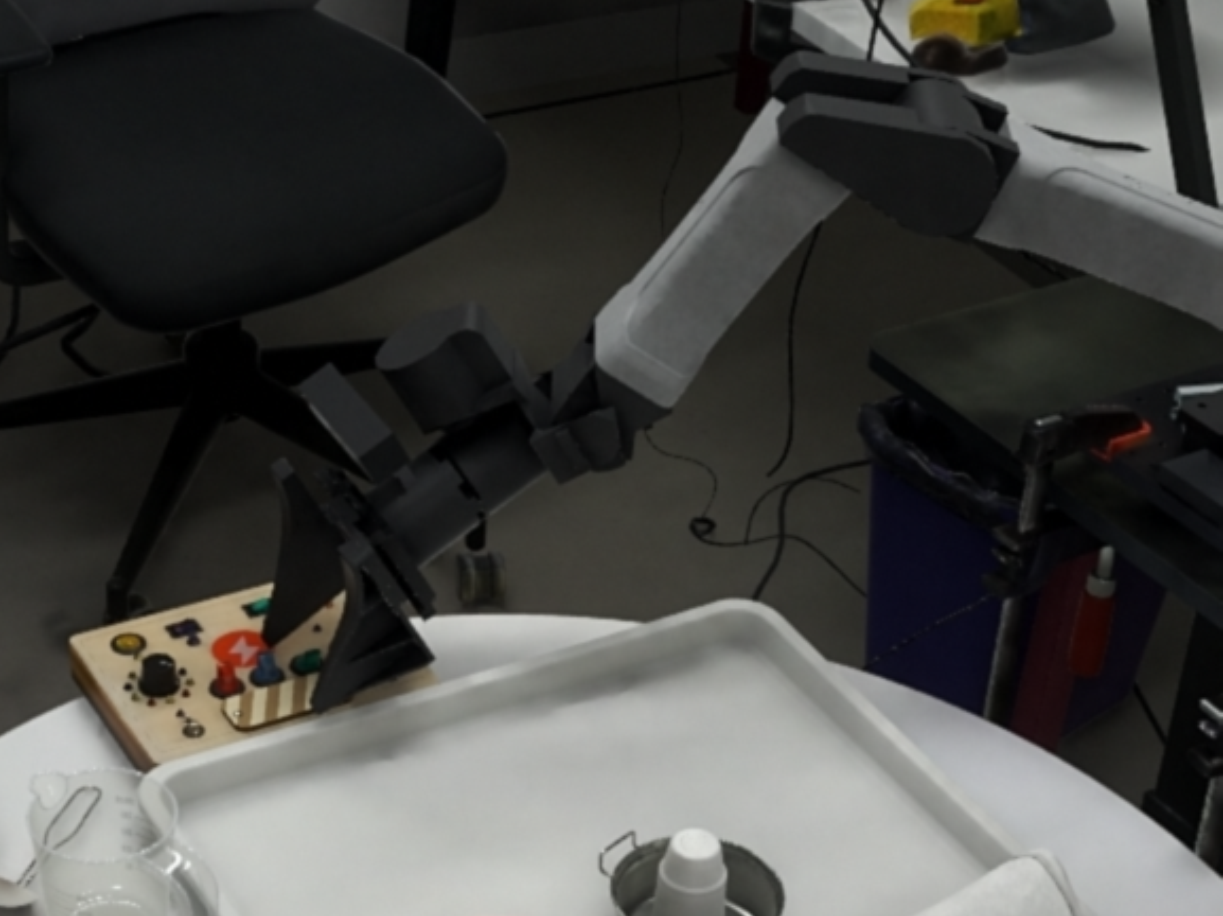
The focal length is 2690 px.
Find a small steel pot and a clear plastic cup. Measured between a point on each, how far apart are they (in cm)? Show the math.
Small steel pot: pixel (742, 887), depth ≈ 156.1 cm
Clear plastic cup: pixel (104, 887), depth ≈ 146.3 cm
Offset in the image plane ≈ 35.4 cm
Depth offset = 156.1 - 146.3 = 9.8 cm
Straight-line distance = sqrt(offset in the image plane^2 + depth offset^2) = sqrt(35.4^2 + 9.8^2) = 36.7 cm
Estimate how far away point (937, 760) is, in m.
1.701
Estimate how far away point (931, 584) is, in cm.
275.7
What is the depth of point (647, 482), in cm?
335.2
